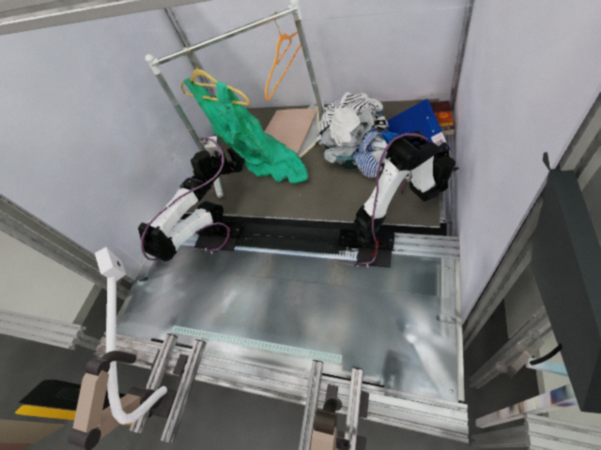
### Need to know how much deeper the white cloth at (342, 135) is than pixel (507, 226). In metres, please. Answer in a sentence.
Measured from the camera, the white cloth at (342, 135) sits behind pixel (507, 226) by 0.74 m.

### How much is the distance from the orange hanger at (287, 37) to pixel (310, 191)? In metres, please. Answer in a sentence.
The Euclidean distance from the orange hanger at (287, 37) to pixel (310, 191) measures 0.60 m.

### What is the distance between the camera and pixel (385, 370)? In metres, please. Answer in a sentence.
The depth of pixel (385, 370) is 0.99 m.

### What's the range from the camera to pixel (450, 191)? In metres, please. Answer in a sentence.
From the lens, pixel (450, 191) is about 1.34 m away.

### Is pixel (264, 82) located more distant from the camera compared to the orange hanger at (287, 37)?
Yep.

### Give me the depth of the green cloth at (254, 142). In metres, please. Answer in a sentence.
Measured from the camera, the green cloth at (254, 142) is 1.41 m away.

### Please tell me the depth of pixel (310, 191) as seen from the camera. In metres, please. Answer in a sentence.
The distance from the camera to pixel (310, 191) comes out to 1.44 m.

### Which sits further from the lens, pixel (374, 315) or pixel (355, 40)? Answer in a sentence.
Out of pixel (355, 40) and pixel (374, 315), the one further from the camera is pixel (355, 40).

